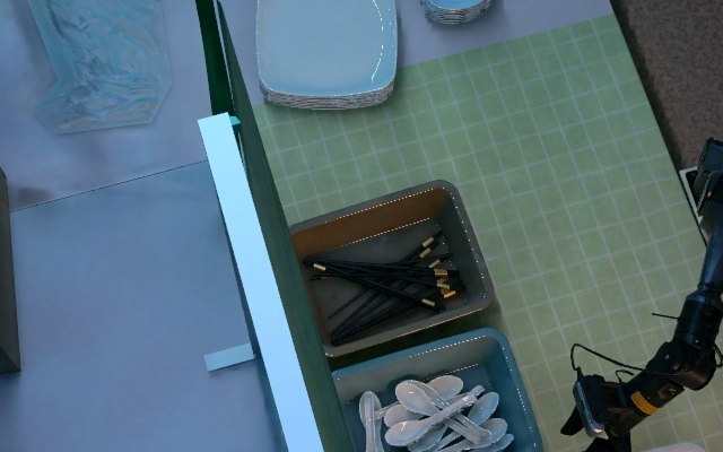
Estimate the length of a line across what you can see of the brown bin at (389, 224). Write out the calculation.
Physical size ~ 23.3 cm
Opposite edges: (371, 199), (413, 332)
Size in pixels = sqrt((413 - 371)**2 + (332 - 199)**2) = 139 px
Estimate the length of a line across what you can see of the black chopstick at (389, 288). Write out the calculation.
Physical size ~ 15.9 cm
Opposite edges: (355, 276), (446, 309)
Size in pixels = sqrt((446 - 355)**2 + (309 - 276)**2) = 97 px
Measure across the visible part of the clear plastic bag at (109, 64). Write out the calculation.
Physical size ~ 20.1 cm
Opposite edges: (53, 66), (169, 63)
Size in pixels = sqrt((169 - 53)**2 + (66 - 63)**2) = 116 px
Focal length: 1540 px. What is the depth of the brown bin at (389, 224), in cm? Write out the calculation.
Distance from the camera = focal length * physical size / size in pixels = 1540 * 23.3 / 139 = 258.1 cm
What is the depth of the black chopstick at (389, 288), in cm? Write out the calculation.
Distance from the camera = focal length * physical size / size in pixels = 1540 * 15.9 / 97 = 252.4 cm
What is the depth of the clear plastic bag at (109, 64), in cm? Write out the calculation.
Distance from the camera = focal length * physical size / size in pixels = 1540 * 20.1 / 116 = 266.8 cm
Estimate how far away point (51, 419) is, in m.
2.471
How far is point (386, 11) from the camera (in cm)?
263.9
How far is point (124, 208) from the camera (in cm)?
258.9
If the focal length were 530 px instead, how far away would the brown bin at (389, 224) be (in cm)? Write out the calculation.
Distance from the camera = focal length * physical size / size in pixels = 530 * 23.3 / 139 = 88.8 cm
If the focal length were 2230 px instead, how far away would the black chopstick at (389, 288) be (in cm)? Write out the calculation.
Distance from the camera = focal length * physical size / size in pixels = 2230 * 15.9 / 97 = 365.5 cm
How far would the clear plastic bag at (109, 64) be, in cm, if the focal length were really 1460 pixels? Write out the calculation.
Distance from the camera = focal length * physical size / size in pixels = 1460 * 20.1 / 116 = 253.0 cm
